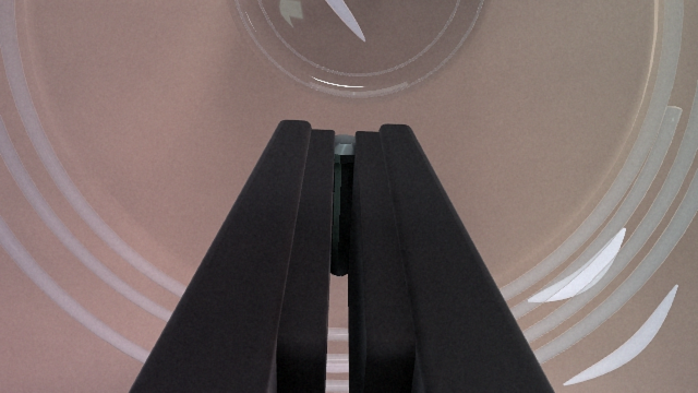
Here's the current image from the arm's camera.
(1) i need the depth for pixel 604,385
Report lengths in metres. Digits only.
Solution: 0.255
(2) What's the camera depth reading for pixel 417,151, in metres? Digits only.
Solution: 0.062
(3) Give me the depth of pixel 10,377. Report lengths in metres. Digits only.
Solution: 0.269
